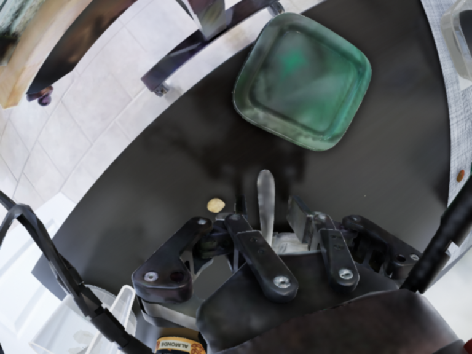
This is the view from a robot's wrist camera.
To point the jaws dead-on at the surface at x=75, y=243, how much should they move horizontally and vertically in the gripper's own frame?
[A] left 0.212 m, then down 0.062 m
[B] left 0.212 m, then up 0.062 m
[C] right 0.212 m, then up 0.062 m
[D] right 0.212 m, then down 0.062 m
A
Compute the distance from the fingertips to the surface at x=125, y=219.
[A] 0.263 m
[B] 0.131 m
B
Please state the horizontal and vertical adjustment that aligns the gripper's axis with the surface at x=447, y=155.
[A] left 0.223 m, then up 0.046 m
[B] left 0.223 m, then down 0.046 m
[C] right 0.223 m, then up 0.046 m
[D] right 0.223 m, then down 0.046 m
C
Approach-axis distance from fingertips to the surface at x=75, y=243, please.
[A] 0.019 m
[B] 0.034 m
A
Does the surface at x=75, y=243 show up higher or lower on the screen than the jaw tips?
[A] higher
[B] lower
B
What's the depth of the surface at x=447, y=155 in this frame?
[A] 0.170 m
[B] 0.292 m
A
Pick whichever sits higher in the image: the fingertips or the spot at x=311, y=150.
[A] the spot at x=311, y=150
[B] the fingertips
A
